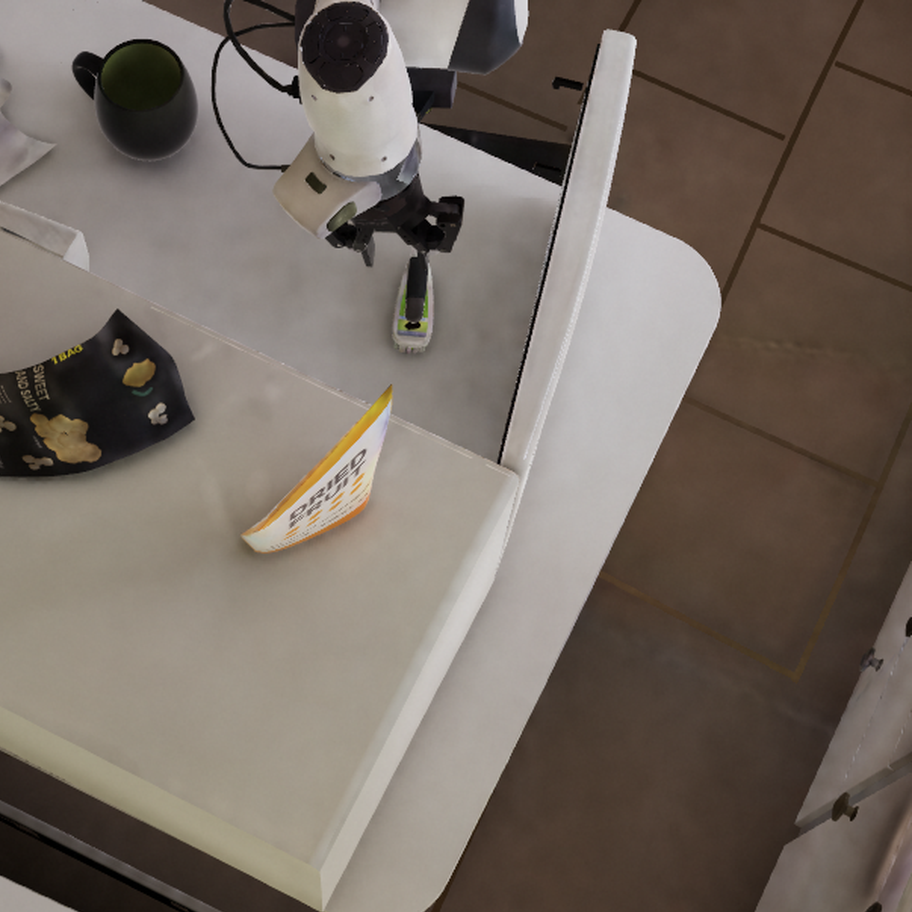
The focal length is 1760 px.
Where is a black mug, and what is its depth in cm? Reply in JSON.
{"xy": [152, 76], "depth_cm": 185.7}
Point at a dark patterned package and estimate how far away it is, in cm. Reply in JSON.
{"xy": [29, 424], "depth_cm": 139.8}
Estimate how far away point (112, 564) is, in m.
1.41
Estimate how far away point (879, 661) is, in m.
2.29
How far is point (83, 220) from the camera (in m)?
1.85
